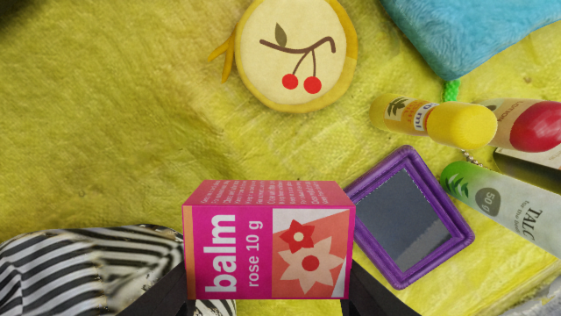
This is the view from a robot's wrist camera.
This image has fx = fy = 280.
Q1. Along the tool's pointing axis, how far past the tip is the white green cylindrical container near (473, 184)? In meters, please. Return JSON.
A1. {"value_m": 0.105}

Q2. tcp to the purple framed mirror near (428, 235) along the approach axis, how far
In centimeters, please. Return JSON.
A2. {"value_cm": 12.8}

